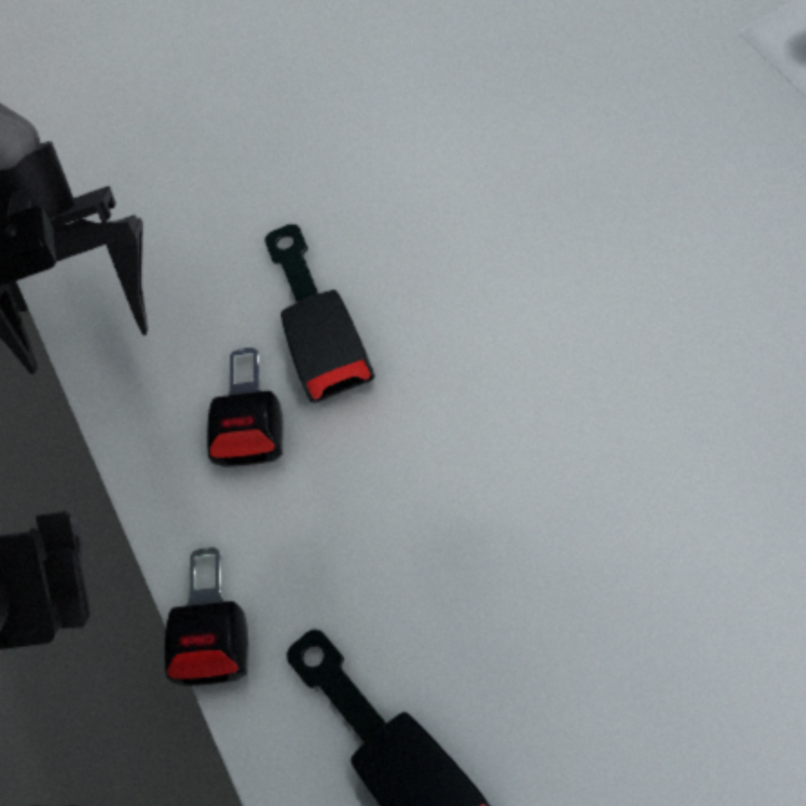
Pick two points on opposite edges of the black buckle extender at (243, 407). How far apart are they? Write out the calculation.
Physical span: about 4.9 cm
Edges: (210, 407), (280, 407)
Span in pixels = 280 - 210 = 70 px
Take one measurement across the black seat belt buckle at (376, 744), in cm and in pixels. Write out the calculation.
Physical span: about 4.5 cm
Edges: (351, 765), (412, 717)
Span in pixels = sqrt((412 - 351)^2 + (765 - 717)^2) = 78 px
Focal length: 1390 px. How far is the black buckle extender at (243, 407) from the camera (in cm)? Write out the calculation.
Distance = focal length * physical span / span in pixels = 1390 * 4.9 / 70 = 97.3 cm
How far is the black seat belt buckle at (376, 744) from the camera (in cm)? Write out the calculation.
Distance = focal length * physical span / span in pixels = 1390 * 4.5 / 78 = 80.2 cm
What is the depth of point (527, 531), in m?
0.886
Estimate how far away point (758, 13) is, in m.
1.067
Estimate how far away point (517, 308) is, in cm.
97.9
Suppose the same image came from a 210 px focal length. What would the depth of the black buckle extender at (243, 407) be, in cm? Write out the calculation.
Distance = focal length * physical span / span in pixels = 210 * 4.9 / 70 = 14.7 cm
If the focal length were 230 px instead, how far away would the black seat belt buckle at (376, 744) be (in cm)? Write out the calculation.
Distance = focal length * physical span / span in pixels = 230 * 4.5 / 78 = 13.3 cm
